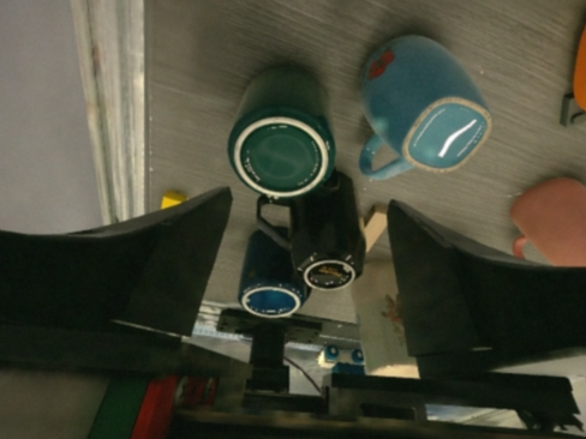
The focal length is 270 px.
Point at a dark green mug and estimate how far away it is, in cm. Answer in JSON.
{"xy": [289, 133], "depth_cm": 19.2}
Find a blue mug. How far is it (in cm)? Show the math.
Location: (396, 79)
Edges: (361, 107), (487, 105)
Size in the image = √((487 - 361)² + (107 - 105)²) = 126 px
Actual size ≈ 9.4 cm
Depth = focal length · actual size / size in the image = 270 · 9.4 / 126 = 20.1 cm
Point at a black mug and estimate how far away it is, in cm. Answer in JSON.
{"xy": [336, 247], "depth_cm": 23.5}
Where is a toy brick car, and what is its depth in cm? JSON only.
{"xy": [329, 355], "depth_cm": 57.2}
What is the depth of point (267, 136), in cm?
19.3
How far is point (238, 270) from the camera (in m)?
0.430
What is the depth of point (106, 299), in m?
0.069
